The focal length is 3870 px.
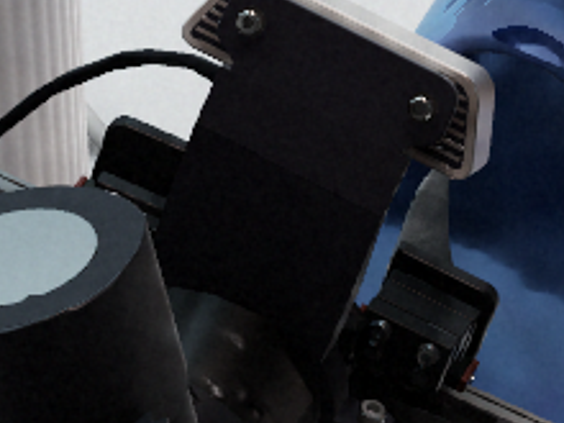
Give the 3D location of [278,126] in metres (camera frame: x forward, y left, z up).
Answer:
(0.902, 0.001, 0.020)

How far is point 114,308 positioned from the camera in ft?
2.714

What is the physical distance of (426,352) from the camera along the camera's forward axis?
0.938 meters

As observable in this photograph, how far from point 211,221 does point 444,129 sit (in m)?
0.063

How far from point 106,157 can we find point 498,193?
0.140m

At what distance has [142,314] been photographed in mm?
837

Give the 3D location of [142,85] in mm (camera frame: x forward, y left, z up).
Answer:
(1231, 44, 40)

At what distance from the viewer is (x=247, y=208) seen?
91.2 centimetres

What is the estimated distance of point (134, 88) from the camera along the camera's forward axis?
1230 mm

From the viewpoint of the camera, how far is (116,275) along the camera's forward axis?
0.827m

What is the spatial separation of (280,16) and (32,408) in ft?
0.402

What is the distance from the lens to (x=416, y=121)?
89.4 cm

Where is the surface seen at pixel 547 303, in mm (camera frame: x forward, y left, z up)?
(1040, -71, -25)

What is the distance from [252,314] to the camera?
926mm

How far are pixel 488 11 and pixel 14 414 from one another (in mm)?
237

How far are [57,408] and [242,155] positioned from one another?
10.3 cm

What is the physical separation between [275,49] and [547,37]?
13.6cm

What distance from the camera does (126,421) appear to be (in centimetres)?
83.8
